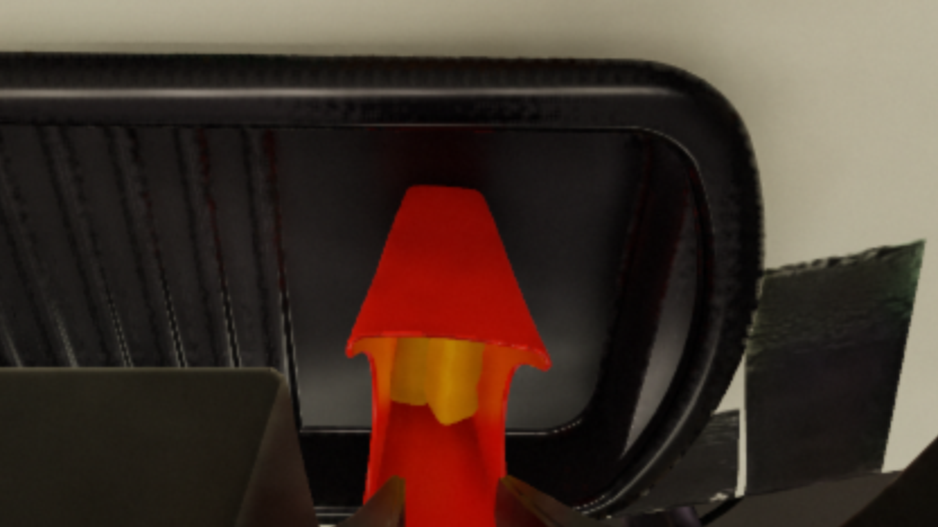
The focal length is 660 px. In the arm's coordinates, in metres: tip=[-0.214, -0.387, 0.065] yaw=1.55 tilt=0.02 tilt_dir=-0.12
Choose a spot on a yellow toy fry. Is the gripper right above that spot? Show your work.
Yellow toy fry: at (411, 347)
Going straight down, the gripper lands at: (441, 345)
Offset right in the image ≈ -0.007 m
Offset up in the image ≈ -0.006 m
Image right, in the arm's axes = (cos(yaw), sin(yaw)) = (cos(1.55), sin(1.55)) = (0.021, 1.000)
Image up, in the arm's axes = (-sin(yaw), cos(yaw)) = (-1.000, 0.021)
Move = offset right × image right + offset up × image up = -0.007 × (0.021, 1.000) + (-0.006) × (-1.000, 0.021) = (0.006, -0.007) m
New position = tip + move = (-0.214, -0.387) + (0.006, -0.007) = (-0.208, -0.394) m
Distance to move = √(0.006² + (-0.007)²) = 0.009 m
Lined up (within 0.02 m)? 0.009 < 0.02, so yes
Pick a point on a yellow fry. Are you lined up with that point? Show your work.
Yellow fry: at (458, 388)
Going straight down, the gripper lands at: (441, 345)
Offset right in the image ≈ 0.005 m
Offset up in the image ≈ -0.014 m
Image right, in the arm's axes = (cos(yaw), sin(yaw)) = (cos(1.55), sin(1.55)) = (0.021, 1.000)
Image up, in the arm's axes = (-sin(yaw), cos(yaw)) = (-1.000, 0.021)
Move = offset right × image right + offset up × image up = 0.005 × (0.021, 1.000) + (-0.014) × (-1.000, 0.021) = (0.014, 0.005) m
New position = tip + move = (-0.214, -0.387) + (0.014, 0.005) = (-0.200, -0.382) m
Distance to move = √(0.014² + 0.005²) = 0.015 m
Lined up (within 0.02 m)? 0.015 < 0.02, so yes
